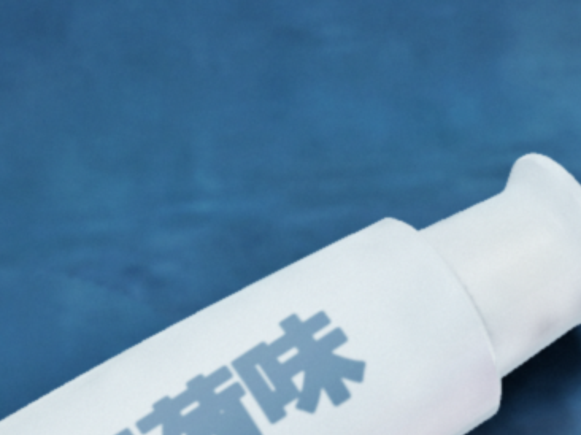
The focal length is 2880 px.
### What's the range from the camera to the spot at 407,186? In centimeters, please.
46.0

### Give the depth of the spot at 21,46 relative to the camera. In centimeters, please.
47.3

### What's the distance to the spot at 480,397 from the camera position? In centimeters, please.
41.6

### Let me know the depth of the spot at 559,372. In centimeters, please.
44.3

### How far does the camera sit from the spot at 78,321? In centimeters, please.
44.7

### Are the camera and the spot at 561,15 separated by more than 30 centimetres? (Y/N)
Y.

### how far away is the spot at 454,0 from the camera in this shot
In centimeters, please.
47.9

